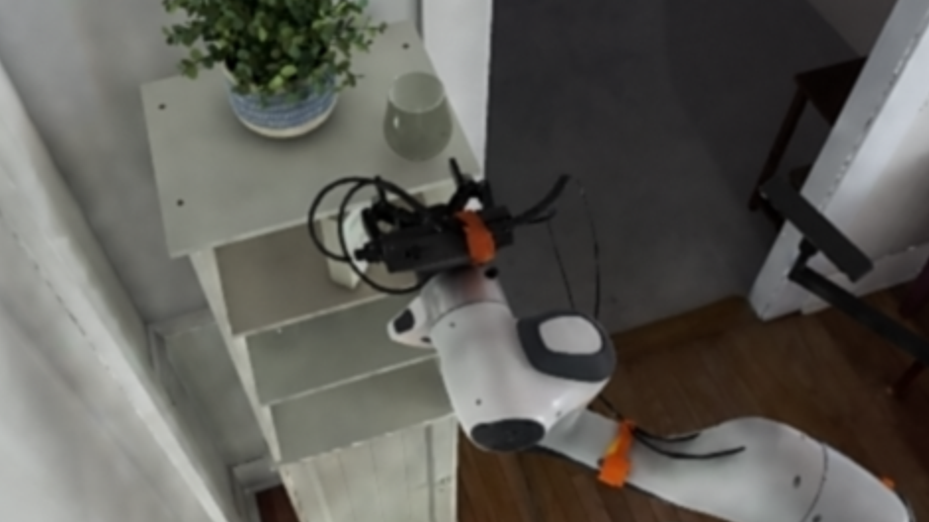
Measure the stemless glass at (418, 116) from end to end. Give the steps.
Physical size ≈ 11.3 cm
Endpoints: (418, 71), (418, 162)
Apparent size = 162 - 71 = 91 px
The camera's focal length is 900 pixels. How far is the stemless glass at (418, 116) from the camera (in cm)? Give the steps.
Depth = focal length · physical size / apparent size = 900 · 11.3 / 91 = 111.8 cm
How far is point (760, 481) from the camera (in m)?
0.866
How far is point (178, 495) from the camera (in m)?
1.573
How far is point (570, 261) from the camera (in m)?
2.937
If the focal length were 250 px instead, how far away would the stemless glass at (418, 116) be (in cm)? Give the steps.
Depth = focal length · physical size / apparent size = 250 · 11.3 / 91 = 31.0 cm
